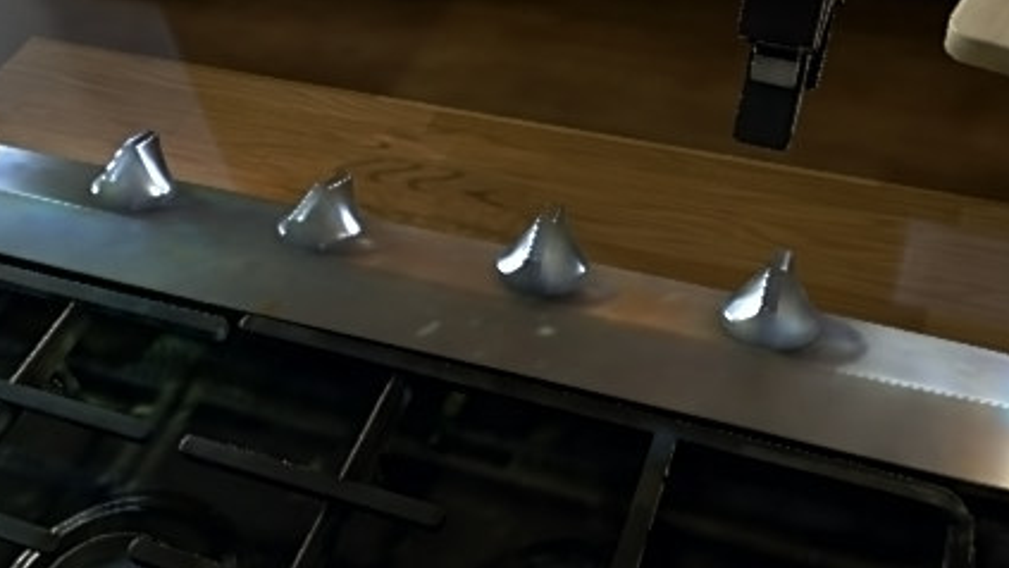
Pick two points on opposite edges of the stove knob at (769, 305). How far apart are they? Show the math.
Physical span ≈ 4.1 cm
Edge pixels: (725, 325), (803, 290)
Apparent span = sqrt((803 - 725)^2 + (325 - 290)^2) = 85 px
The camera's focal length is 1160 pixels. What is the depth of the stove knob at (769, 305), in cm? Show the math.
Distance = focal length * physical span / apparent span = 1160 * 4.1 / 85 = 56.0 cm
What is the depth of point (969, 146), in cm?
189.2
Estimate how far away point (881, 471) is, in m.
0.47
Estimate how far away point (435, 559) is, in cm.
51.1
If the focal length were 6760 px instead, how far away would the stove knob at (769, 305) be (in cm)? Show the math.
Distance = focal length * physical span / apparent span = 6760 * 4.1 / 85 = 326.1 cm
